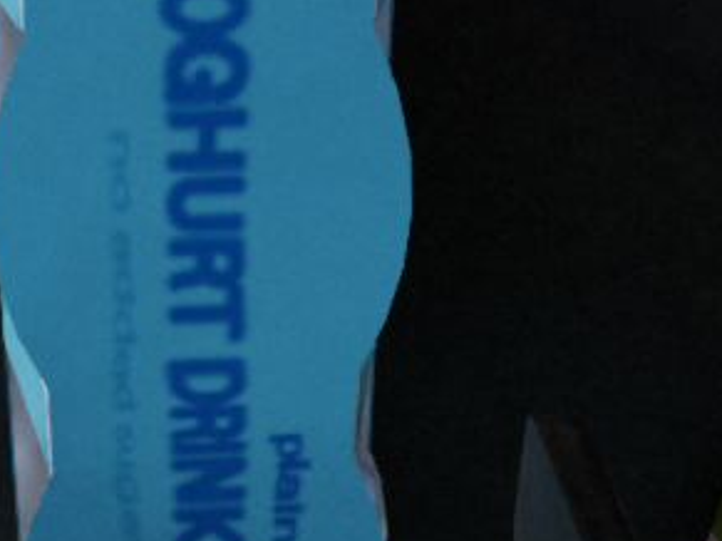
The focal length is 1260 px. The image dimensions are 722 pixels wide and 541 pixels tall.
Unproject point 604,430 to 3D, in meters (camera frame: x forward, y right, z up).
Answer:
(0.306, 0.057, -0.038)

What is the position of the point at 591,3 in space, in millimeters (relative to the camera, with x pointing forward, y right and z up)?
(261, 47, 54)

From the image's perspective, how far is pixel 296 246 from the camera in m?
0.168

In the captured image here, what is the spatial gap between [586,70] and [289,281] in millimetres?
120

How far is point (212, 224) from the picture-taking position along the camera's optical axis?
0.164 m

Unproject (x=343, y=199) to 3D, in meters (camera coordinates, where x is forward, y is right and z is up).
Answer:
(0.166, -0.002, 0.009)

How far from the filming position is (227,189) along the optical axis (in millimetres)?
163

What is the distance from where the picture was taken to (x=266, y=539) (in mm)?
187

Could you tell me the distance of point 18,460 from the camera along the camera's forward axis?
0.224m

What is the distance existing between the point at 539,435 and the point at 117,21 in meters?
0.074

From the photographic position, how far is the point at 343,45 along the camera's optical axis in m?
0.157

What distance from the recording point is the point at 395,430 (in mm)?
300

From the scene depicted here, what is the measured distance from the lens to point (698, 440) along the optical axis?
31.0 cm

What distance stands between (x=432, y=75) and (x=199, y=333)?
0.366ft

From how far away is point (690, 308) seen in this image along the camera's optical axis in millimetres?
294
